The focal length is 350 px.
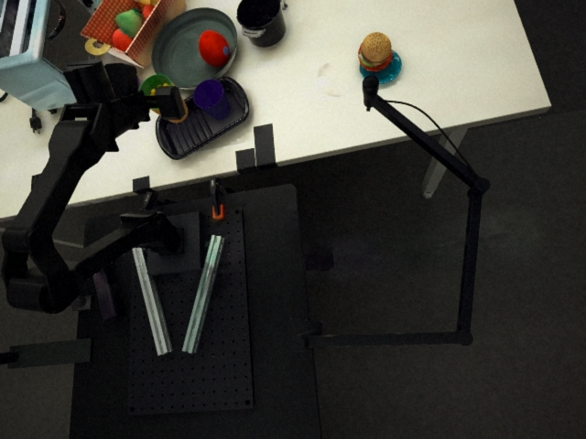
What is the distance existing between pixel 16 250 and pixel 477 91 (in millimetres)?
914

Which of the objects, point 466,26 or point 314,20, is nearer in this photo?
point 466,26

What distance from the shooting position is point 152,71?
3.304 ft

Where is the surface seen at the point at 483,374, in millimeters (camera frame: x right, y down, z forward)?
(717, 583, 1325)

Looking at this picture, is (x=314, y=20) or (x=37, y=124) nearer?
(x=314, y=20)

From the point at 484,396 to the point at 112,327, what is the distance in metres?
1.298

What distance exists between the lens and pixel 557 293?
1338mm

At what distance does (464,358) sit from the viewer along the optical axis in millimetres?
1351

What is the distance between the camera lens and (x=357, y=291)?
149.5cm

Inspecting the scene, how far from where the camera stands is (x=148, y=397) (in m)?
0.808

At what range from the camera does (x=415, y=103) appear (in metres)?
0.814

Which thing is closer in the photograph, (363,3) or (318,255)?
(363,3)

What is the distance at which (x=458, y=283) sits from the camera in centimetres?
141.9

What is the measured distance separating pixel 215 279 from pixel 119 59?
728mm

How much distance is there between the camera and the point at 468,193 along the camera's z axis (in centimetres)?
63.4

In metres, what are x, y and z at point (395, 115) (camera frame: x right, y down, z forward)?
(0.190, -0.193, 0.655)

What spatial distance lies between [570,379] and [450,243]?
61.8 centimetres

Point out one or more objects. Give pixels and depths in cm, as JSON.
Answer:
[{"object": "toy hamburger", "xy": [370, 49], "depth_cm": 79.4}, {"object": "green plush toy", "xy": [132, 22], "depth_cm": 100.7}, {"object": "red toy", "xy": [213, 56], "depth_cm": 90.0}, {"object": "purple cup", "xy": [212, 93], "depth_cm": 89.4}, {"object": "black pot", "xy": [259, 22], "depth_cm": 96.5}, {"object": "small blue plate", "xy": [383, 77], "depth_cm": 84.4}]
